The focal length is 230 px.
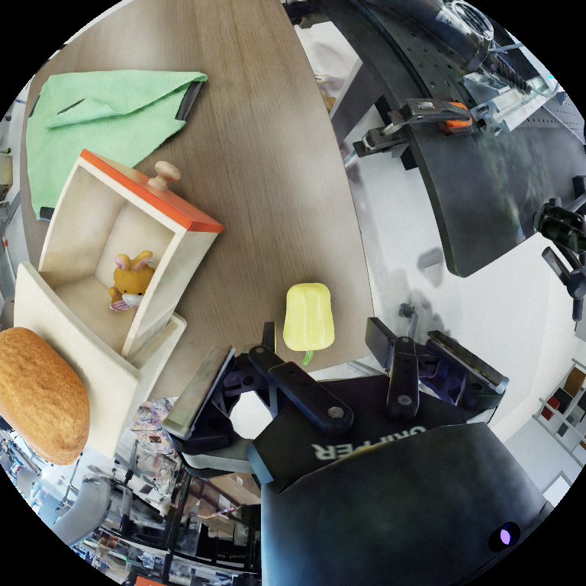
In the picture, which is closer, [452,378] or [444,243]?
[452,378]

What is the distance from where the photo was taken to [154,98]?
150 millimetres

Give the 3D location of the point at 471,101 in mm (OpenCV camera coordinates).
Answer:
(206, -222, 147)

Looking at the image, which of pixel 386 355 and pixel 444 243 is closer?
pixel 386 355

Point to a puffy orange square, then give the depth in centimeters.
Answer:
(58, 412), 7.5 centimeters

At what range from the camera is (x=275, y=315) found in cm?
23.0

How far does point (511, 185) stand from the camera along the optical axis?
187 mm

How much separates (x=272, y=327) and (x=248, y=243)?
0.314 ft

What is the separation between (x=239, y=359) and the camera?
0.383 ft

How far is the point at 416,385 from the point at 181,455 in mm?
92

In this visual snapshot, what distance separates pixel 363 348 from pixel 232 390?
17.7 cm

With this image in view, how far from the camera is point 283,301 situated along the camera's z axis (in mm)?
226

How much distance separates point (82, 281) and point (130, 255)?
0.06 m

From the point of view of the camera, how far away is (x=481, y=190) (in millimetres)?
189

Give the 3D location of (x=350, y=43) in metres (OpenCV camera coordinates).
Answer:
(0.065, -0.281, 0.148)

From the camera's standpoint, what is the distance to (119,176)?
0.10 m

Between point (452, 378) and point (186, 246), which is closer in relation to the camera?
point (452, 378)

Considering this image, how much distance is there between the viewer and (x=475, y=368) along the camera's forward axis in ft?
0.27

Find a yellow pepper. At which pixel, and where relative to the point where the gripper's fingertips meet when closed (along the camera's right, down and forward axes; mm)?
(304, 313), offset (-11, -9, 20)
